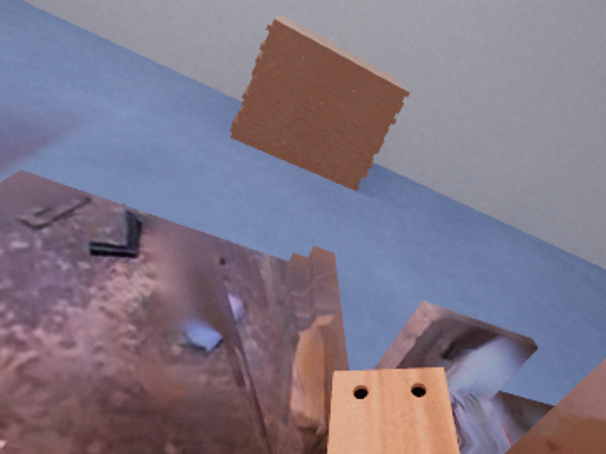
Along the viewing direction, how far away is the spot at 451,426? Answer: About 124 millimeters.
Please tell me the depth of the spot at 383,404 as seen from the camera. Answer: About 136 millimeters.
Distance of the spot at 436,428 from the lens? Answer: About 125 millimeters.
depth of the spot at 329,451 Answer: About 127 millimeters.
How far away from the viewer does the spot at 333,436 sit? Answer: About 131 millimeters.
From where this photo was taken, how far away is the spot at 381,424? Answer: About 130 millimeters.
